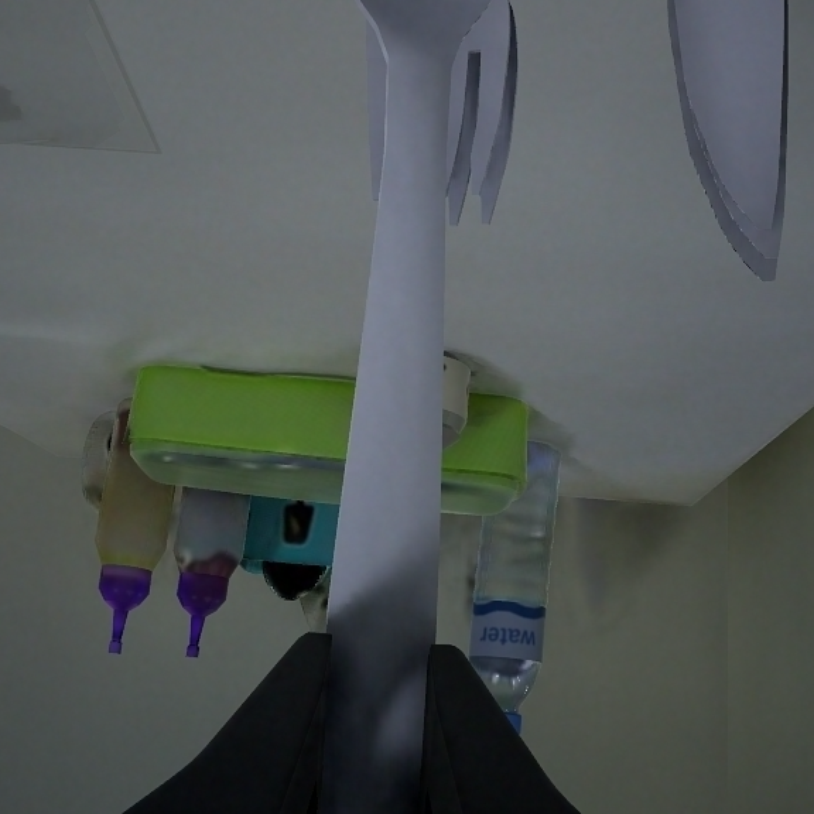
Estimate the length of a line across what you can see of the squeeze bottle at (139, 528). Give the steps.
True span: about 5.7 cm
Edge pixels: (97, 521), (167, 533)
Span in the image = sqrt((167 - 97)^2 + (533 - 521)^2) = 71 px
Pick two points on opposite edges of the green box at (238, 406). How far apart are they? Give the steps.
True span: about 6.0 cm
Edge pixels: (237, 450), (240, 373)
Span in the image = sqrt((240 - 237)^2 + (450 - 373)^2) = 77 px
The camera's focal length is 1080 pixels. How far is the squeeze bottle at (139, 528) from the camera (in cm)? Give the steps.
Depth = focal length * true span / span in the image = 1080 * 5.7 / 71 = 86.7 cm
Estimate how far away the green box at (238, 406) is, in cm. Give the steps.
Depth = focal length * true span / span in the image = 1080 * 6.0 / 77 = 84.2 cm
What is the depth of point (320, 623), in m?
0.964
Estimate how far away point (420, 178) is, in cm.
11.7
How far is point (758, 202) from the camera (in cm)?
16.8
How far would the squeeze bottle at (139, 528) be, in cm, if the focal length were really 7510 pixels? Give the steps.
Depth = focal length * true span / span in the image = 7510 * 5.7 / 71 = 602.9 cm
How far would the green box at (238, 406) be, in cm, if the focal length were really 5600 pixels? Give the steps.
Depth = focal length * true span / span in the image = 5600 * 6.0 / 77 = 436.4 cm
